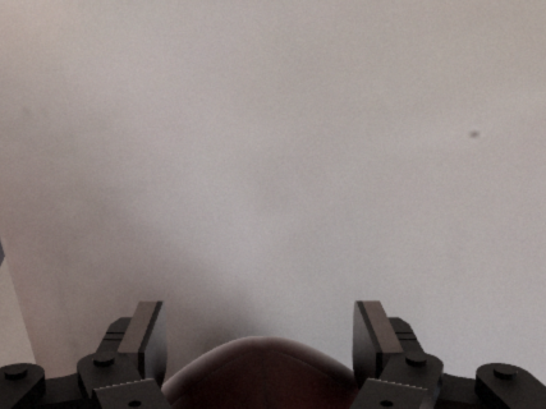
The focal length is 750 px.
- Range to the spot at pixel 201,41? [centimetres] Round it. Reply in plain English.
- The depth of the spot at pixel 201,41 is 21 cm.
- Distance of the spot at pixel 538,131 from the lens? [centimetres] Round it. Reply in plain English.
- The distance from the camera to the spot at pixel 538,131 is 23 cm.
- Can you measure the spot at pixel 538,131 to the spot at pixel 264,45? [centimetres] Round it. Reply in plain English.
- Going straight from the spot at pixel 538,131 to the spot at pixel 264,45 covers 9 cm.
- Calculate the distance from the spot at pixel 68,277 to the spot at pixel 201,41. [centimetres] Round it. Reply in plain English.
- The actual distance between the spot at pixel 68,277 and the spot at pixel 201,41 is close to 10 cm.
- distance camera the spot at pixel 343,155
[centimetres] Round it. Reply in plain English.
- The distance between the lens and the spot at pixel 343,155 is 24 cm.
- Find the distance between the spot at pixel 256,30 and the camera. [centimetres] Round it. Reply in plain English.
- From the viewpoint of this photo, the spot at pixel 256,30 is 21 cm away.
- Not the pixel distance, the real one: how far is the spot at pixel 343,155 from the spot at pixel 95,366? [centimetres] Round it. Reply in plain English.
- The Euclidean distance from the spot at pixel 343,155 to the spot at pixel 95,366 measures 11 cm.
